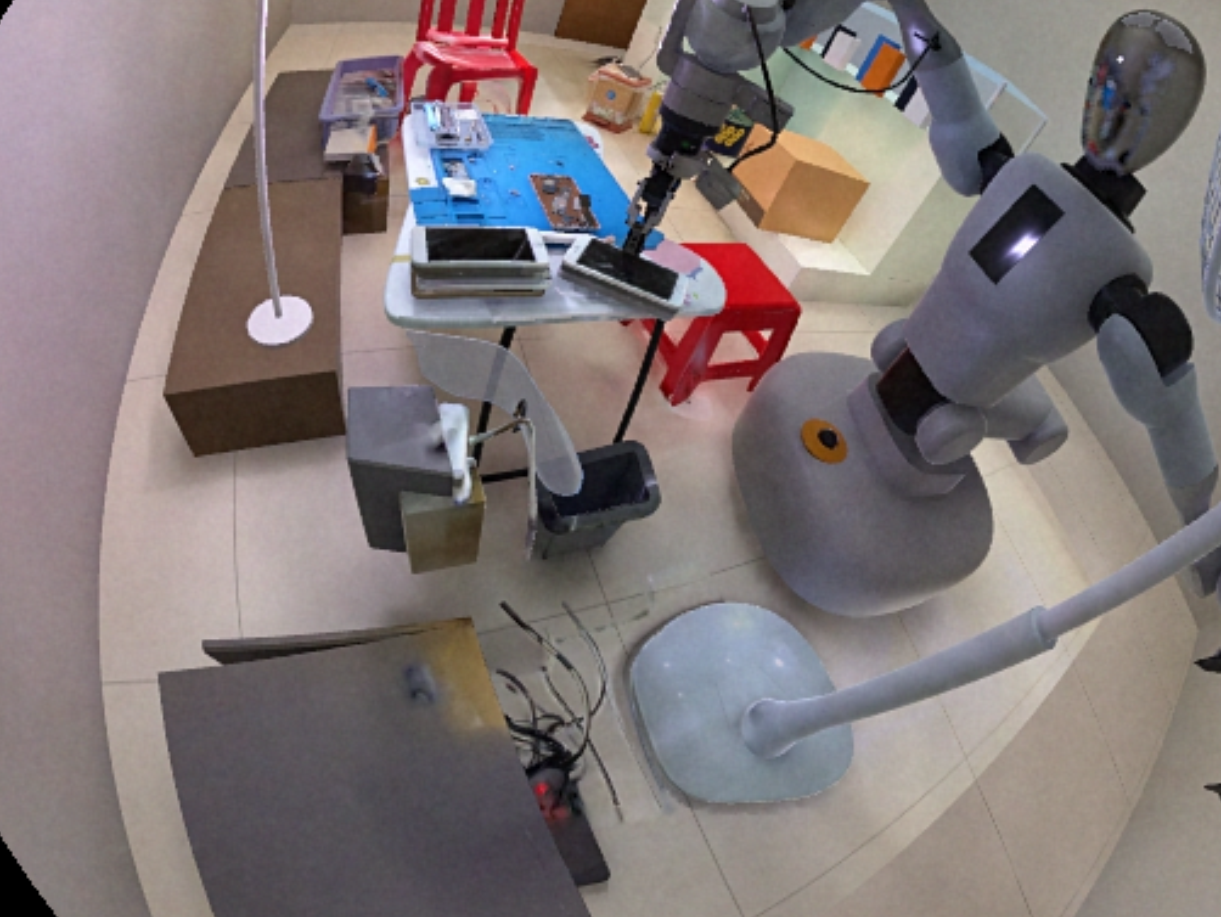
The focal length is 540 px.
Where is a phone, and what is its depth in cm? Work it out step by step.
Location: (594, 259)
Edge pixels: (571, 247), (685, 294)
Span in the image = √((685 - 571)² + (294 - 247)²) = 123 px
Physical span ≈ 15.4 cm
Distance from the camera = focal length · physical span / span in the image = 540 · 15.4 / 123 = 67.6 cm
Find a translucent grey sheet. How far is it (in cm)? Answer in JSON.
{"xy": [460, 368], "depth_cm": 57.0}
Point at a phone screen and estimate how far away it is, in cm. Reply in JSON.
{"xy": [487, 249], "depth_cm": 55.5}
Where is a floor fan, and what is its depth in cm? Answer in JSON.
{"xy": [728, 733], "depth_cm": 74.2}
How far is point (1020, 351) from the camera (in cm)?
63.4
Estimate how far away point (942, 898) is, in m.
0.684
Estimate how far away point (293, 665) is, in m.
0.480
